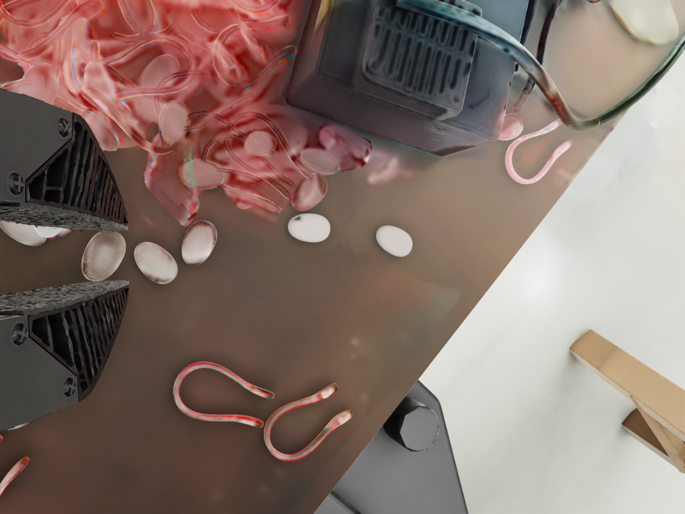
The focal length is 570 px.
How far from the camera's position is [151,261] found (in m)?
0.21

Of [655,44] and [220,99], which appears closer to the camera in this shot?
[220,99]

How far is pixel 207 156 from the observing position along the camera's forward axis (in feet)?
0.73

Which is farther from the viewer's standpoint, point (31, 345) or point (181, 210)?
point (181, 210)

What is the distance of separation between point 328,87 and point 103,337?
0.11 m

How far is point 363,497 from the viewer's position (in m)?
0.69

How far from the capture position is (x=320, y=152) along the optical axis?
0.24 meters

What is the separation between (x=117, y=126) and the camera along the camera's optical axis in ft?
0.68

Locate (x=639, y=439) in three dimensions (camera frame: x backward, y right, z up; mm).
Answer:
(-1162, 600, -368)

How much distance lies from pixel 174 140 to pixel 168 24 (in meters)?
0.04

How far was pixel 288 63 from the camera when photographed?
0.23 m

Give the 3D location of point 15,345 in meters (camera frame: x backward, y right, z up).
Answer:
(-0.122, -0.069, -0.019)

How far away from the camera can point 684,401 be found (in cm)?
91.4

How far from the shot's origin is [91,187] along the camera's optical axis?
0.513ft

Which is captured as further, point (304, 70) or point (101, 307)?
point (304, 70)

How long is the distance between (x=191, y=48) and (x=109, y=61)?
31 millimetres

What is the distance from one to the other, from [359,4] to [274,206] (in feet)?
0.26
